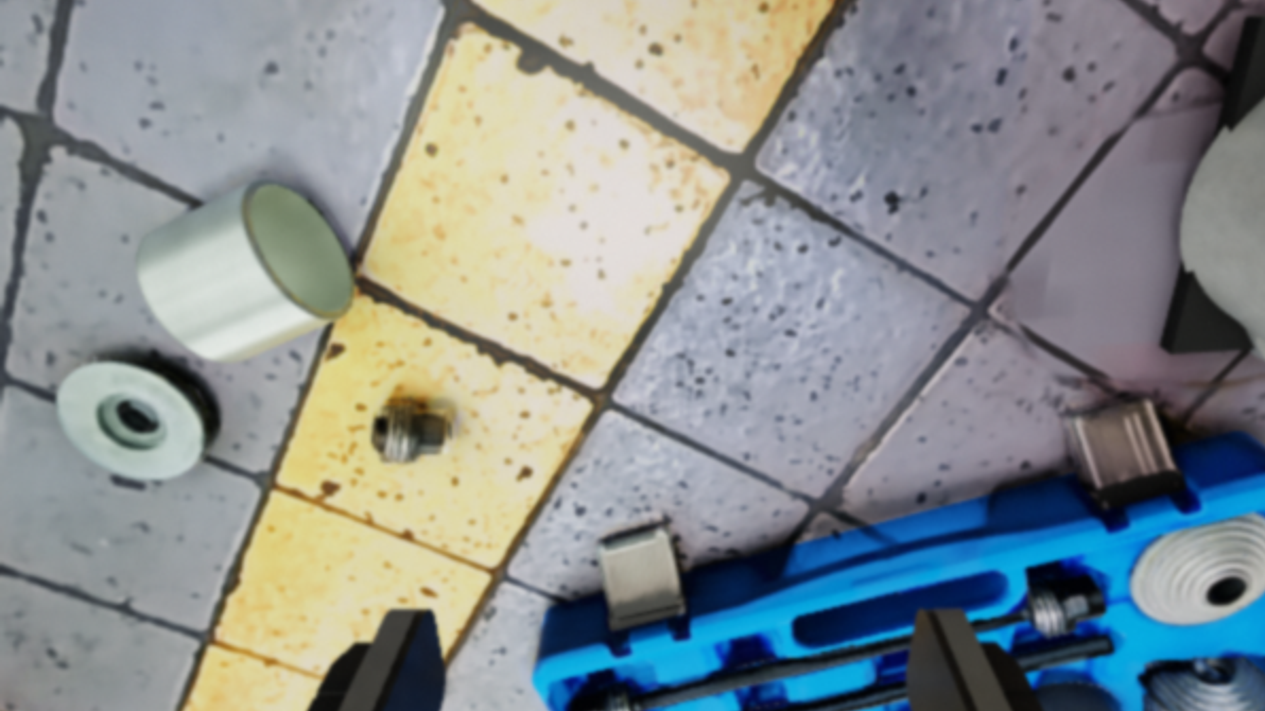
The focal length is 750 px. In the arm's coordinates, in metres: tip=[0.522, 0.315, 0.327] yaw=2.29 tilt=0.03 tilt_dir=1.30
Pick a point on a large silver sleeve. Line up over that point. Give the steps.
Large silver sleeve: at (228, 300)
Spot straight below the gripper: (668, 214)
Error right in the picture ≈ -0.196 m
Error up in the picture ≈ -0.019 m
Picture right, in the arm's axes = (cos(yaw), sin(yaw)) = (cos(2.29), sin(2.29)) = (-0.659, 0.752)
Picture up, in the arm's axes = (-sin(yaw), cos(yaw)) = (-0.752, -0.659)
Move = error right * picture right + error up * picture up = -0.196 * (-0.659, 0.752) + (-0.019) * (-0.752, -0.659) = (0.143, -0.135) m
Target = tip + move = (0.522, 0.315) + (0.143, -0.135) = (0.665, 0.180) m
Length of the move = sqrt(0.143^2 + (-0.135)^2) = 0.197 m
Lined up already (within 0.02 m)? 0.197 >= 0.02, so no
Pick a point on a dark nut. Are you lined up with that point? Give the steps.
Dark nut: at (434, 429)
Spot straight below the gripper: (668, 214)
Error right in the picture ≈ -0.133 m
Error up in the picture ≈ -0.115 m
Picture right, in the arm's axes = (cos(yaw), sin(yaw)) = (cos(2.29), sin(2.29)) = (-0.659, 0.752)
Picture up, in the arm's axes = (-sin(yaw), cos(yaw)) = (-0.752, -0.659)
Move = error right * picture right + error up * picture up = -0.133 * (-0.659, 0.752) + (-0.115) * (-0.752, -0.659) = (0.174, -0.024) m
Target = tip + move = (0.522, 0.315) + (0.174, -0.024) = (0.696, 0.291) m
Length of the move = sqrt(0.174^2 + (-0.024)^2) = 0.176 m
Lined up (within 0.02 m)? 0.176 >= 0.02, so no
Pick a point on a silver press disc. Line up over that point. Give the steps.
Silver press disc: at (94, 423)
Spot straight below the gripper: (668, 214)
Error right in the picture ≈ -0.321 m
Error up in the picture ≈ -0.112 m
Picture right, in the arm's axes = (cos(yaw), sin(yaw)) = (cos(2.29), sin(2.29)) = (-0.659, 0.752)
Picture up, in the arm's axes = (-sin(yaw), cos(yaw)) = (-0.752, -0.659)
Move = error right * picture right + error up * picture up = -0.321 * (-0.659, 0.752) + (-0.112) * (-0.752, -0.659) = (0.296, -0.168) m
Target = tip + move = (0.522, 0.315) + (0.296, -0.168) = (0.818, 0.147) m
Length of the move = sqrt(0.296^2 + (-0.168)^2) = 0.340 m
Lined up already (within 0.02 m)? 0.340 >= 0.02, so no
